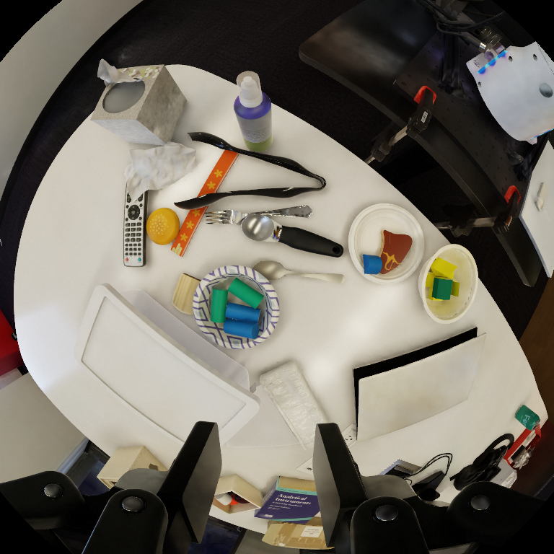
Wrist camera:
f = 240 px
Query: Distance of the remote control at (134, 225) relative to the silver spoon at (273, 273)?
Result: roughly 281 mm
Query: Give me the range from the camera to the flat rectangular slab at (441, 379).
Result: roughly 430 mm
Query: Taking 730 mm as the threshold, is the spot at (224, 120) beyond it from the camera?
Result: no
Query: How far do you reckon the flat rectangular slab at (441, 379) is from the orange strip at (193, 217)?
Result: roughly 630 mm
